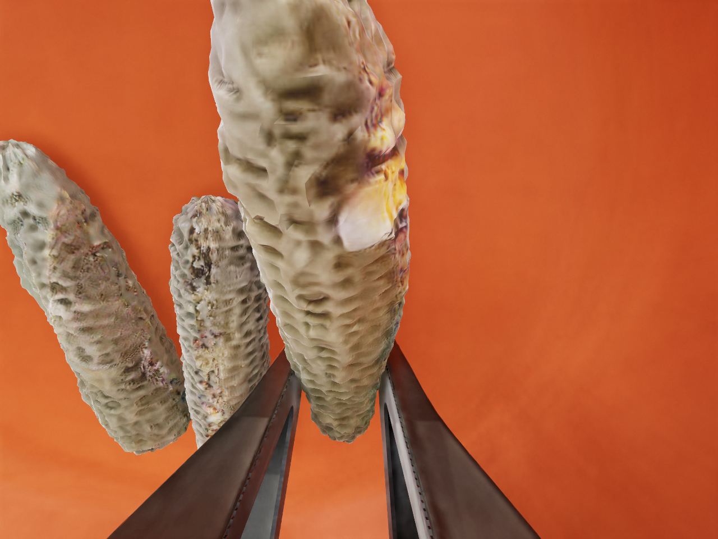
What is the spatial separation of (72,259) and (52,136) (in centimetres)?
3.4

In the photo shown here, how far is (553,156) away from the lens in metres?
0.086

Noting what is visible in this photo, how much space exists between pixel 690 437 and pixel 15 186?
187 mm

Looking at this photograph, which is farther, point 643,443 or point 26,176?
point 643,443

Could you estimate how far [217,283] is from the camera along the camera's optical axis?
3.11 inches

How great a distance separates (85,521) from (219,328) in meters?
0.179

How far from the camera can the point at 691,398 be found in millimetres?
85

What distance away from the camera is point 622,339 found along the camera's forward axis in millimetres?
100

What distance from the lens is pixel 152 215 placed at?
3.70 inches

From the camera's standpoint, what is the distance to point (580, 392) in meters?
0.115

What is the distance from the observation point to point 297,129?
0.035m

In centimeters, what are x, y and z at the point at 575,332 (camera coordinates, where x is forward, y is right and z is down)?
(11.2, 8.0, 2.3)

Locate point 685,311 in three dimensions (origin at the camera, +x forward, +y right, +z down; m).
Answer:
(0.083, 0.089, 0.011)

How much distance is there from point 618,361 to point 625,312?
1.8cm

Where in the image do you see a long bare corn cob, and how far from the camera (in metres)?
(300,91), 0.033 metres

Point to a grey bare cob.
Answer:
[100,348]

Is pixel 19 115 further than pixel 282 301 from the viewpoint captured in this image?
Yes

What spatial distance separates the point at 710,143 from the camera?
67 millimetres

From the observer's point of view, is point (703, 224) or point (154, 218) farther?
point (154, 218)
